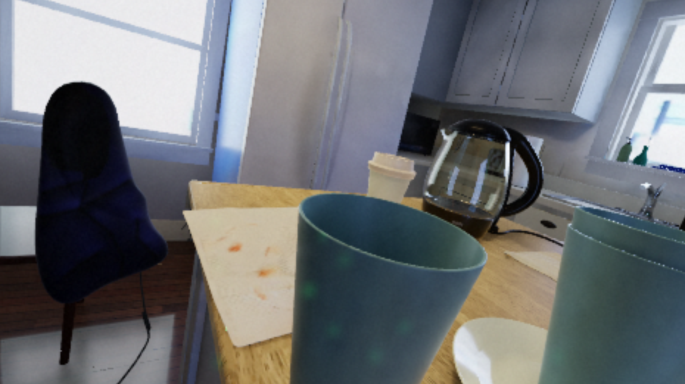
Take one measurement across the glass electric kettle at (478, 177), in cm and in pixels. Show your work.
Actual size: about 21.1 cm
Opposite edges: (431, 161), (535, 198)
Apparent size = sqrt((535 - 431)^2 + (198 - 161)^2) = 110 px
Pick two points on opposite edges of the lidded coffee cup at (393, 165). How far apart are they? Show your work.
Actual size: about 8.4 cm
Opposite edges: (370, 160), (415, 171)
Apparent size = sqrt((415 - 370)^2 + (171 - 160)^2) = 46 px
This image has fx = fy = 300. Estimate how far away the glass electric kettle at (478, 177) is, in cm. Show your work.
Depth = focal length * actual size / apparent size = 300 * 21.1 / 110 = 57.5 cm
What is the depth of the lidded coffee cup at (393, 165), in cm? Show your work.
Depth = focal length * actual size / apparent size = 300 * 8.4 / 46 = 54.8 cm
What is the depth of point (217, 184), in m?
0.56
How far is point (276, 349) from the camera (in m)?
0.22
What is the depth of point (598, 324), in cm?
17.2
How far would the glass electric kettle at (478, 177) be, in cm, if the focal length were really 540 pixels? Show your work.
Depth = focal length * actual size / apparent size = 540 * 21.1 / 110 = 103.6 cm
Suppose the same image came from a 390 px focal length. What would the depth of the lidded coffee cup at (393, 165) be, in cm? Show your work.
Depth = focal length * actual size / apparent size = 390 * 8.4 / 46 = 71.2 cm
